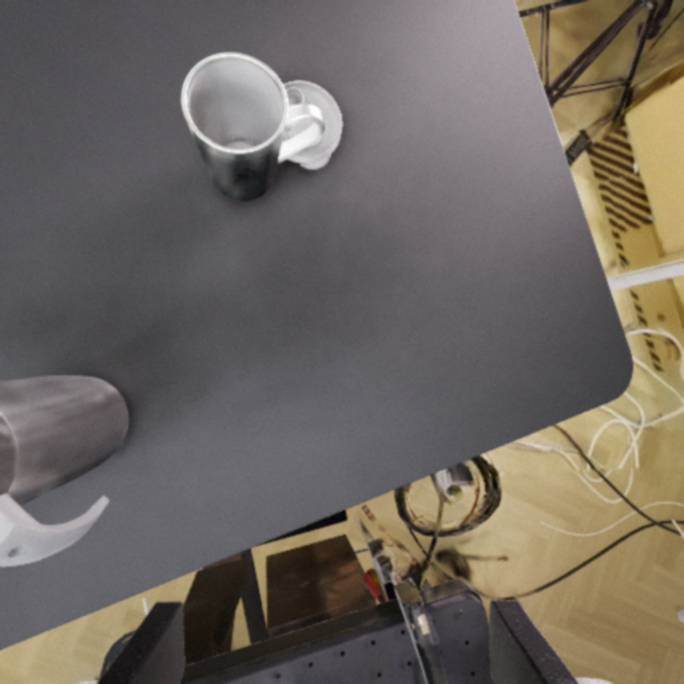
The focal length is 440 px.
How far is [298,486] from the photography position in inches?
18.41

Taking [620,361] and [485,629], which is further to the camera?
[620,361]

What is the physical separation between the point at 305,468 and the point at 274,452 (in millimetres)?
37

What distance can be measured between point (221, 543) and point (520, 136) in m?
0.58

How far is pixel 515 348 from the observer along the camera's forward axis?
524mm

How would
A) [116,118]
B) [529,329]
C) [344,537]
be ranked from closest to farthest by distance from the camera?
1. [116,118]
2. [529,329]
3. [344,537]

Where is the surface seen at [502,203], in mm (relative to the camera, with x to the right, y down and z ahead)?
(196, -168, 533)

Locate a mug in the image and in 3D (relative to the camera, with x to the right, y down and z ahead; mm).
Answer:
[246, 154], at (-77, -152, 356)

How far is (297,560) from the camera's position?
107.6 cm

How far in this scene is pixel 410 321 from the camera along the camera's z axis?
1.648ft

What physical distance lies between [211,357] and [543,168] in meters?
0.46

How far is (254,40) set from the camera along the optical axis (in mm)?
490

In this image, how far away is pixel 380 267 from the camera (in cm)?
50.0

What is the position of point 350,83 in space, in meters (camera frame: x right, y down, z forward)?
(0.010, -0.299, 0.508)

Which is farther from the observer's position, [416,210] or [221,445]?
[416,210]

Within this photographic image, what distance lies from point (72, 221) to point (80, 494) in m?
0.27

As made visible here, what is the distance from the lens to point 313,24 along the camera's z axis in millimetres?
504

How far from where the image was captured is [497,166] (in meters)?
0.54

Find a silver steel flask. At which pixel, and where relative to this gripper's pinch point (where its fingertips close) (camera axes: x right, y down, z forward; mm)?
(62, 414), offset (-194, -32, 170)
